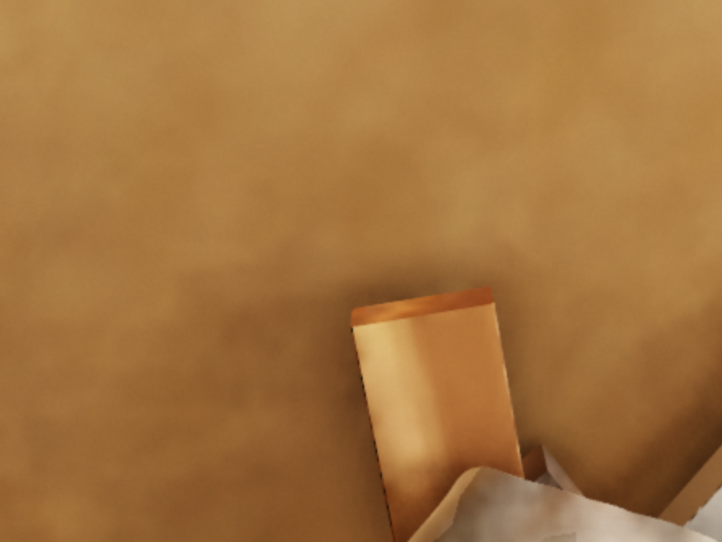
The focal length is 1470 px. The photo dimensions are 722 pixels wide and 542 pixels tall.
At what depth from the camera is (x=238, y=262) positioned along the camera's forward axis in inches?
7.33

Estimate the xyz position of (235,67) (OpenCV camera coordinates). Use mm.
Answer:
(-15, -25, 180)

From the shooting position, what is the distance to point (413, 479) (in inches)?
6.52

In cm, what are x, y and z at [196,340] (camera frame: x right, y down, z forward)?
(-2.1, 0.9, 18.9)

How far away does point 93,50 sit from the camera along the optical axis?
0.589 feet

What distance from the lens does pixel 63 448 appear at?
0.636ft

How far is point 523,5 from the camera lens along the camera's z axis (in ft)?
0.579

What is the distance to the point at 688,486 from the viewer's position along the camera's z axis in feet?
0.592

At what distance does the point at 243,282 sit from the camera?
0.187m

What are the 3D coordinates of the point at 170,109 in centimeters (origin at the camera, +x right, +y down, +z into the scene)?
(-2.3, -2.0, 18.1)

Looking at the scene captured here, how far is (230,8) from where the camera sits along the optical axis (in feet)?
0.583

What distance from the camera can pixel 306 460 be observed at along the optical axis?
193 millimetres
